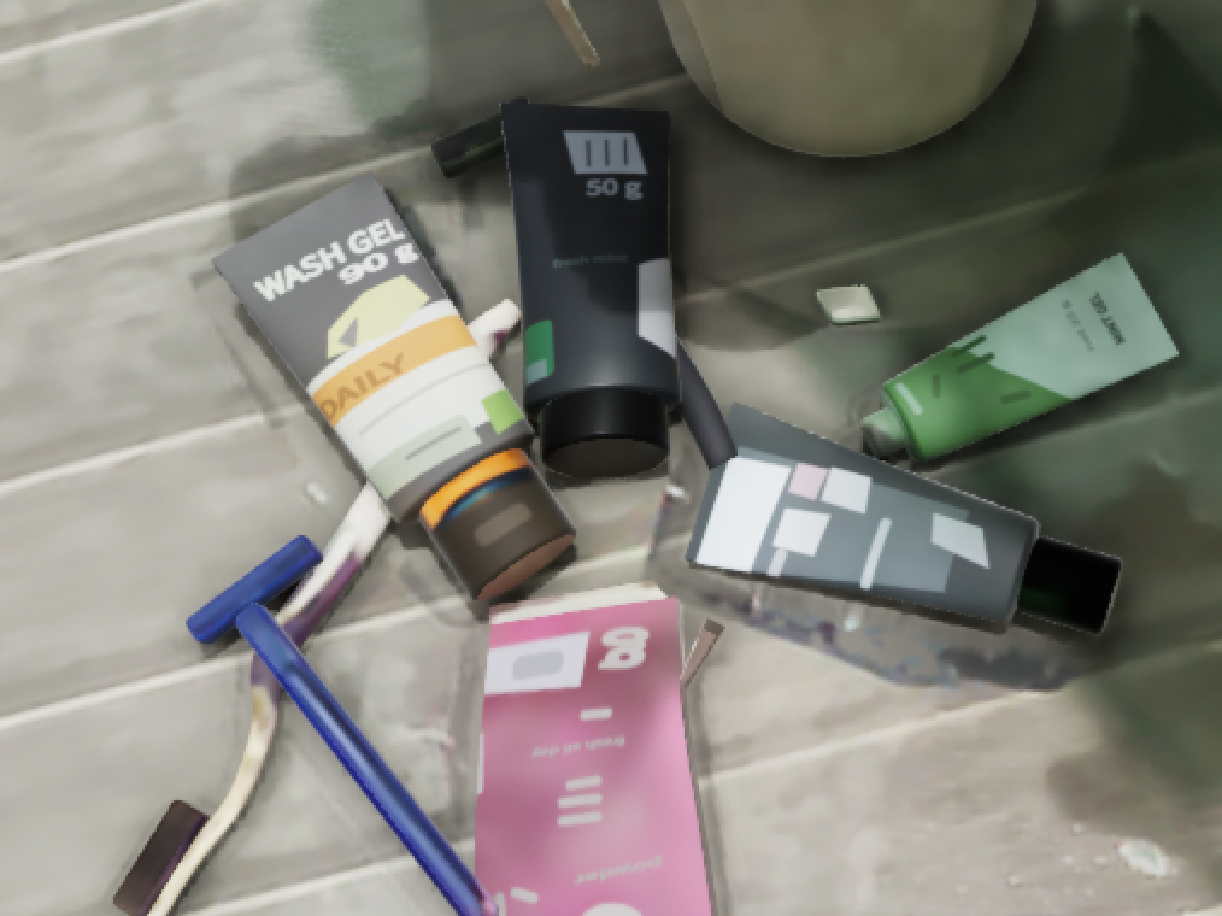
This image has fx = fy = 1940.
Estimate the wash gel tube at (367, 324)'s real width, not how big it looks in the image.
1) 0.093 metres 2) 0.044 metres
2

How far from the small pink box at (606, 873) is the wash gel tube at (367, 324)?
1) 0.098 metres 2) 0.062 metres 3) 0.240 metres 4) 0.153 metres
4

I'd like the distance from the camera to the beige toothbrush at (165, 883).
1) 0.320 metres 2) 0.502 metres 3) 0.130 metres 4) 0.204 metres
2

